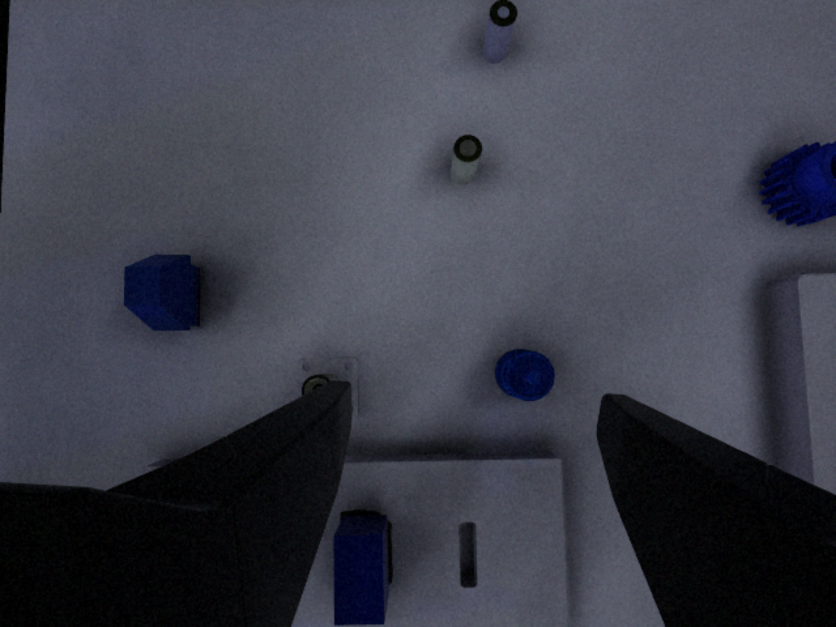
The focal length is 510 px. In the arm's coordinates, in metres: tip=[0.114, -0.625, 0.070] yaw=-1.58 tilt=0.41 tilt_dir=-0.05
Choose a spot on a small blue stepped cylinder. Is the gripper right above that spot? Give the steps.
Small blue stepped cylinder: pixel (528, 369)
Going straight down, the gripper lands at: (460, 395)
Gap right in the image ≈ 0.017 m
Gap up in the image ≈ 0.009 m
Image right, in the arm's axes = (cos(yaw), sin(yaw)) = (cos(-1.58), sin(-1.58)) = (-0.009, -1.000)
Image up, in the arm's axes = (-sin(yaw), cos(yaw)) = (1.000, -0.009)
Move = gap right × image right + gap up × image up = 0.017 × (-0.009, -1.000) + 0.009 × (1.000, -0.009) = (0.009, -0.017) m
Target = tip + move = (0.114, -0.625) + (0.009, -0.017) = (0.123, -0.642) m
Length of the move = √(0.009² + (-0.017)²) = 0.019 m
Lined up (within 0.02 m)? 0.019 < 0.02, so yes
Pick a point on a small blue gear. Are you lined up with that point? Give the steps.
Small blue gear: pixel (785, 191)
Going straight down, the gripper lands at: (460, 395)
Gap right in the image ≈ 0.089 m
Gap up in the image ≈ 0.062 m
Image right, in the arm's axes = (cos(yaw), sin(yaw)) = (cos(-1.58), sin(-1.58)) = (-0.009, -1.000)
Image up, in the arm's axes = (-sin(yaw), cos(yaw)) = (1.000, -0.009)
Move = gap right × image right + gap up × image up = 0.089 × (-0.009, -1.000) + 0.062 × (1.000, -0.009) = (0.061, -0.090) m
Target = tip + move = (0.114, -0.625) + (0.061, -0.090) = (0.175, -0.715) m
Length of the move = √(0.061² + (-0.090)²) = 0.109 m
Lined up (within 0.02 m)? 0.109 ≥ 0.02, so no
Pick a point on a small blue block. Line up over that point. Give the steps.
Small blue block: pixel (158, 299)
Going straight down, the gripper lands at: (460, 395)
Gap right in the image ≈ -0.078 m
Gap up in the image ≈ 0.022 m
Image right, in the arm's axes = (cos(yaw), sin(yaw)) = (cos(-1.58), sin(-1.58)) = (-0.009, -1.000)
Image up, in the arm's axes = (-sin(yaw), cos(yaw)) = (1.000, -0.009)
Move = gap right × image right + gap up × image up = -0.078 × (-0.009, -1.000) + 0.022 × (1.000, -0.009) = (0.023, 0.078) m
Target = tip + move = (0.114, -0.625) + (0.023, 0.078) = (0.137, -0.547) m
Length of the move = √(0.023² + 0.078²) = 0.081 m
Lined up to begin with (within 0.02 m)? 0.081 ≥ 0.02, so no
